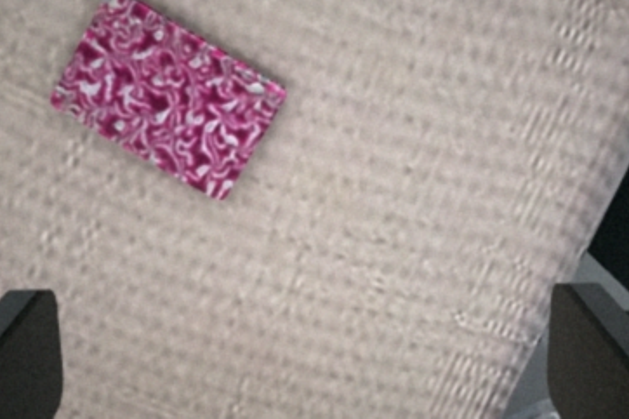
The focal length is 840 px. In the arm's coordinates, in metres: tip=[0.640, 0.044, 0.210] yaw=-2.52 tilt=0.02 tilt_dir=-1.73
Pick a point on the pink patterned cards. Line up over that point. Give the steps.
Pink patterned cards: pixel (155, 108)
Going straight down, the gripper lands at: (299, 115)
Gap right in the picture ≈ -0.063 m
Gap up in the picture ≈ 0.005 m
Picture right, in the arm's axes = (cos(yaw), sin(yaw)) = (cos(-2.52), sin(-2.52)) = (-0.813, -0.582)
Picture up, in the arm's axes = (-sin(yaw), cos(yaw)) = (0.582, -0.813)
Move = gap right × picture right + gap up × picture up = -0.063 × (-0.813, -0.582) + 0.005 × (0.582, -0.813) = (0.054, 0.033) m
Target = tip + move = (0.640, 0.044) + (0.054, 0.033) = (0.694, 0.077) m
Length of the move = √(0.054² + 0.033²) = 0.063 m
Already lined up (within 0.02 m)? 0.063 ≥ 0.02, so no
